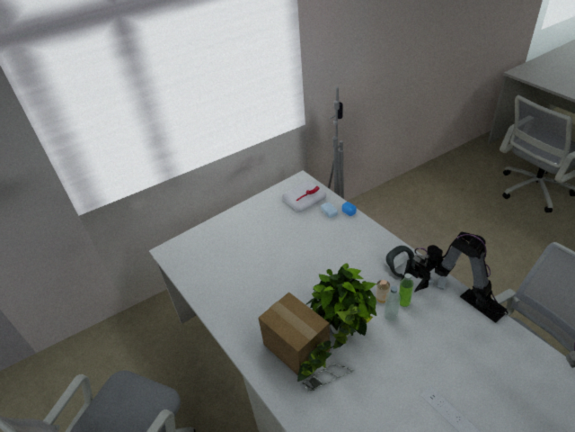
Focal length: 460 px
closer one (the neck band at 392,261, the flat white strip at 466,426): the flat white strip
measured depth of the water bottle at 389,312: 2.25 meters
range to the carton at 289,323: 2.07 meters
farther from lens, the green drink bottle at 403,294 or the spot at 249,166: the spot at 249,166
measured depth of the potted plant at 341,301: 2.05 meters
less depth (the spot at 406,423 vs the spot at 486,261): the spot at 406,423
